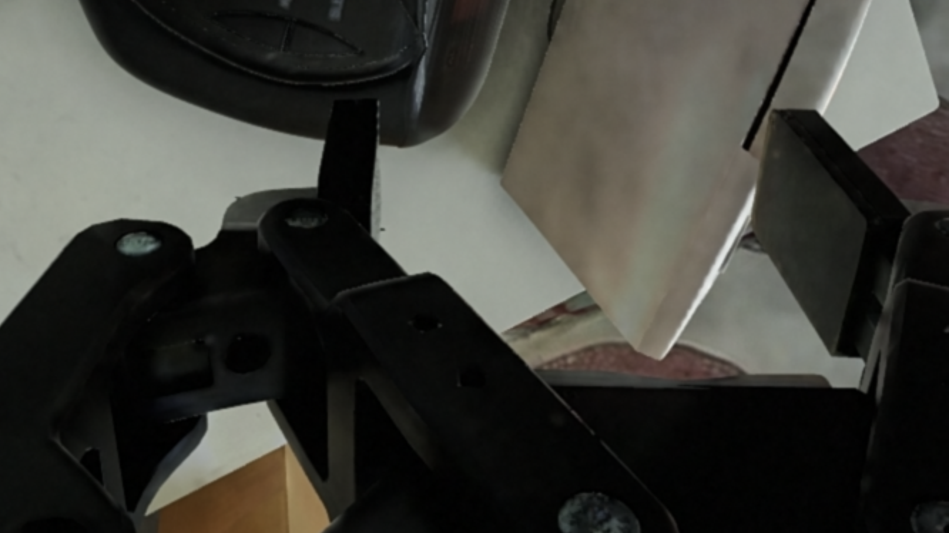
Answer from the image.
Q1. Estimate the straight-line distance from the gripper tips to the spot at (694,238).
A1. 68 millimetres

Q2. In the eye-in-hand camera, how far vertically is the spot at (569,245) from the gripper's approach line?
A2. Down 61 millimetres

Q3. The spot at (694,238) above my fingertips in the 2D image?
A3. No

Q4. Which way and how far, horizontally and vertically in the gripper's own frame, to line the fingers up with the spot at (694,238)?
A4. Right 37 millimetres / down 41 millimetres

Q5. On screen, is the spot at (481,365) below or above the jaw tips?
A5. Below

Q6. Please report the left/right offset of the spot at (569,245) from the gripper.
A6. Right 16 millimetres

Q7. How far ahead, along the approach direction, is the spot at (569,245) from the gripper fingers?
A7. 73 millimetres

